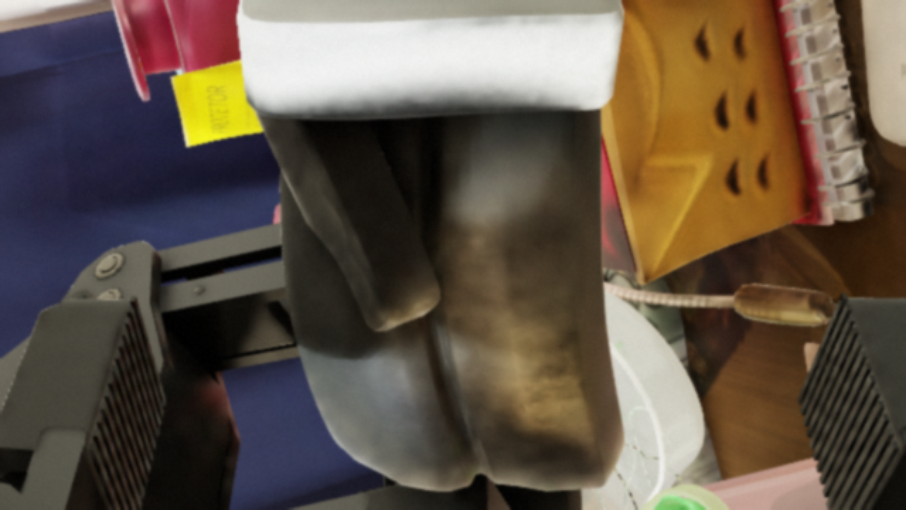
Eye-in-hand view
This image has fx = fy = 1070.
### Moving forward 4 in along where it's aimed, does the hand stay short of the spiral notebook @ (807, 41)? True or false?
True

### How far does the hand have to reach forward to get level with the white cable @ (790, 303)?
6.2 in or so.

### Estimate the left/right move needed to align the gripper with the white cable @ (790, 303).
About 4.1 in right.

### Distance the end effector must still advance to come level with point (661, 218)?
About 5.9 in along the axis.

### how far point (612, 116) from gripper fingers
Approximately 8.0 in.

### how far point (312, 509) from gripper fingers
Something like 2.0 in.

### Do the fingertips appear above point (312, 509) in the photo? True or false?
True.

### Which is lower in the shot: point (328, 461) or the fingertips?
Point (328, 461) is lower in the shot.

